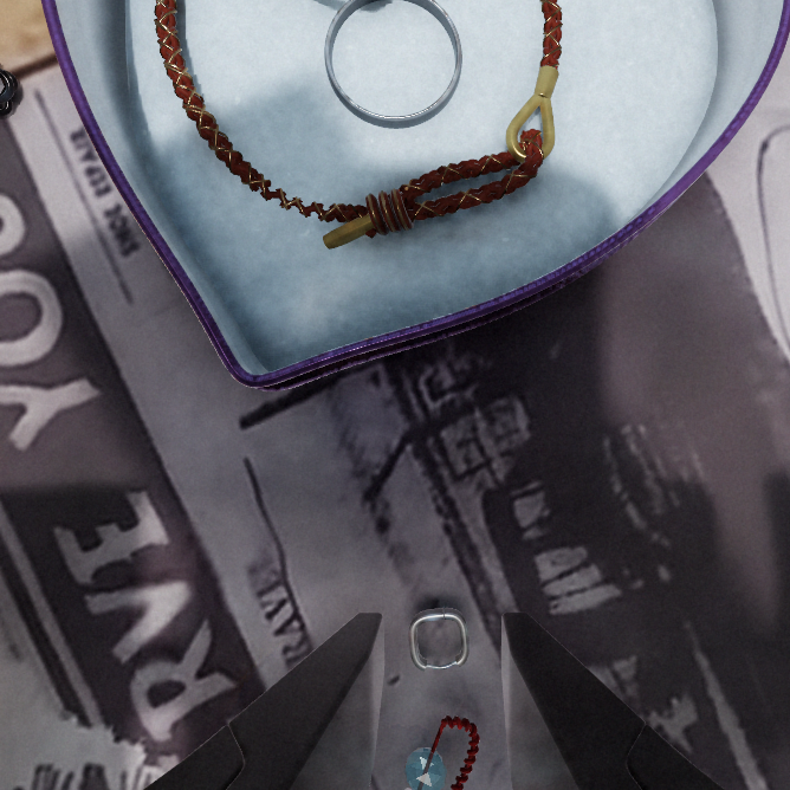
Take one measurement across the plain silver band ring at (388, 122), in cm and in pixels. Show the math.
Physical size ≈ 2.1 cm
Edges: (327, 77), (459, 41)
Apparent size = √((459 - 327)² + (77 - 41)²) = 137 px
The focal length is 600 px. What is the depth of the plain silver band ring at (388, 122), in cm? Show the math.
Distance = focal length × physical size / apparent size = 600 × 2.1 / 137 = 9.2 cm
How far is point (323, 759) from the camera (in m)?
0.064
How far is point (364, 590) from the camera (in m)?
0.109
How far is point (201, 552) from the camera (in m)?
0.109
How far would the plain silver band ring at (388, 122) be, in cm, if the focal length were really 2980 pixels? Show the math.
Distance = focal length × physical size / apparent size = 2980 × 2.1 / 137 = 45.7 cm
